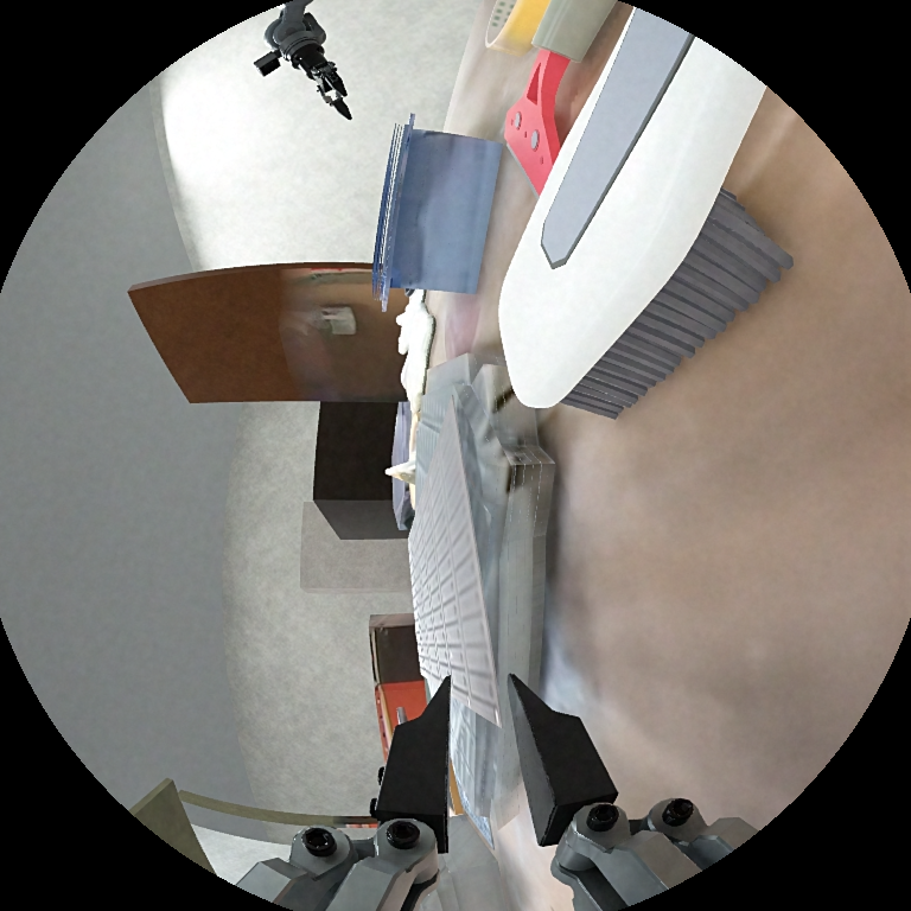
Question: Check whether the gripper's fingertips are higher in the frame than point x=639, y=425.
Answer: No.

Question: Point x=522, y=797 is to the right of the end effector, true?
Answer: Yes.

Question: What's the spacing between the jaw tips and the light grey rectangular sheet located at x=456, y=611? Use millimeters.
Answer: 34 millimeters.

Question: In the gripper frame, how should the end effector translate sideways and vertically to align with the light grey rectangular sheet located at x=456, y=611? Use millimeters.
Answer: 8 millimeters left; 13 millimeters up.

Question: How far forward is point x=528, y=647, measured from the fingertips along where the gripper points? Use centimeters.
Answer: 2.7 centimeters.

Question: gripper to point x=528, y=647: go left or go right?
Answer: Right.

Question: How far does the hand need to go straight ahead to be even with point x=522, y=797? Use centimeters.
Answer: 2.1 centimeters.

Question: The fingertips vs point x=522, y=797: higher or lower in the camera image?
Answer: Higher.

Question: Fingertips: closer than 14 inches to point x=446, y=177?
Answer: Yes.

